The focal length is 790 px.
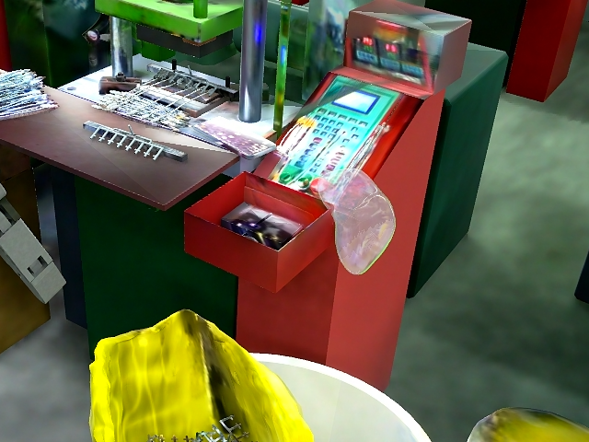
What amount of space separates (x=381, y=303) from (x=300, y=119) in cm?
48.2

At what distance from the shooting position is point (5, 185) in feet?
6.273

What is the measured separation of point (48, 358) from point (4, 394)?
15.9 centimetres

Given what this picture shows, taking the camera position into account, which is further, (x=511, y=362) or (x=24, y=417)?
(x=511, y=362)

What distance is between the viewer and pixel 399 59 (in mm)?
1618

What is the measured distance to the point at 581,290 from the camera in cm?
248.1

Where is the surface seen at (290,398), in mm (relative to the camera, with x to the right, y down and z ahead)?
(-7, 282, 1253)

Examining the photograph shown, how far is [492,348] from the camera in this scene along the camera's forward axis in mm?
2288

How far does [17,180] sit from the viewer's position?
1941 mm

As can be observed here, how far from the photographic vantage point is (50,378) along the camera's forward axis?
6.717ft

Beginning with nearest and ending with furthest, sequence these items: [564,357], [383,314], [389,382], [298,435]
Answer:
1. [298,435]
2. [383,314]
3. [389,382]
4. [564,357]

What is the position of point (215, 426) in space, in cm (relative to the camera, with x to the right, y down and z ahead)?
(-13.3, 34.7, 132.7)

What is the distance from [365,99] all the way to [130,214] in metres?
0.585

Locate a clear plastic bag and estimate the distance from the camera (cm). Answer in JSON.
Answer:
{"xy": [361, 213], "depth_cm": 136.9}

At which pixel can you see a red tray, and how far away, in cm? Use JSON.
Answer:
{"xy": [217, 248], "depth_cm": 136.7}

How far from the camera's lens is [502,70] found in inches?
95.32

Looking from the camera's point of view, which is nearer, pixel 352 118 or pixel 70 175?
pixel 352 118

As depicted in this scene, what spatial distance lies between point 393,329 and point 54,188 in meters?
0.928

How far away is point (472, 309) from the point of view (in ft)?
7.981

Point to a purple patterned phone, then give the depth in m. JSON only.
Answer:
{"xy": [249, 151], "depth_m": 1.484}
